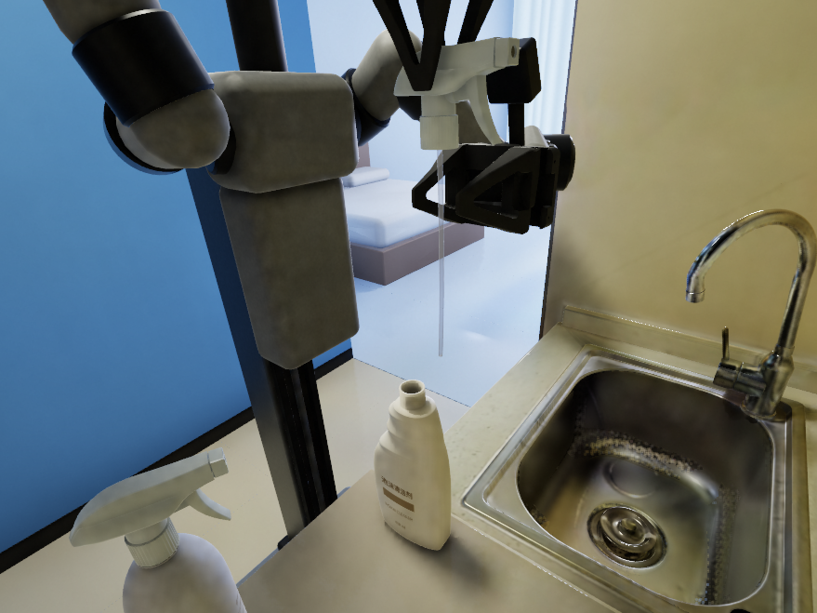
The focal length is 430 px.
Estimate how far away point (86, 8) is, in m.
0.325
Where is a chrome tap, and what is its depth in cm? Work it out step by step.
Position in the image: (762, 393)
Endpoints: (748, 415), (777, 344)
Apparent size = sqrt((777 - 748)^2 + (415 - 344)^2) = 77 px
Physical size: about 12.3 cm
Distance = focal length * physical size / apparent size = 430 * 12.3 / 77 = 68.7 cm
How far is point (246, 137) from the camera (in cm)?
50.0
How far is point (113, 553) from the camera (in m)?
1.394
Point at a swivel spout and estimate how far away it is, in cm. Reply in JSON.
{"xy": [808, 245], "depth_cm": 55.2}
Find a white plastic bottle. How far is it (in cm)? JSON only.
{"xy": [419, 445], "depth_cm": 41.5}
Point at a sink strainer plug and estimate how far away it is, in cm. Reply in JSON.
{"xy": [637, 533], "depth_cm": 71.0}
